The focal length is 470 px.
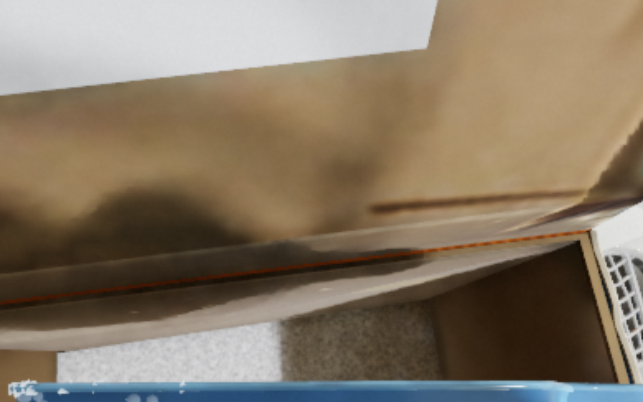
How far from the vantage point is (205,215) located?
10.6cm

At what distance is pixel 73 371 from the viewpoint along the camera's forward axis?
0.310m

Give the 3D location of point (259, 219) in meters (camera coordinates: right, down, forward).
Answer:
(-0.015, 0.005, 0.110)

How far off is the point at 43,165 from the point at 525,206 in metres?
0.109

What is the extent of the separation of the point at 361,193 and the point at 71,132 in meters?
0.060

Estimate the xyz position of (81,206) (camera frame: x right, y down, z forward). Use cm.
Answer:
(-5.2, 0.2, 9.8)

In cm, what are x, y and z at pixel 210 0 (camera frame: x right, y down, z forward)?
(-1.6, -2.8, 7.0)

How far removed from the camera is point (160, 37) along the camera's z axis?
72 millimetres

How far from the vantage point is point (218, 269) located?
14.4cm

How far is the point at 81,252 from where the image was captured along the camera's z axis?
110 mm

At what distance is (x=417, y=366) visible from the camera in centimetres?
32.5

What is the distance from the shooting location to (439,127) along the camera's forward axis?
0.315 ft

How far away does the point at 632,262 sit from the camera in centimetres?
44.0

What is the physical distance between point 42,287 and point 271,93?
0.101m

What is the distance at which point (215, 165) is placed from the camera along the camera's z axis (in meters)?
0.095
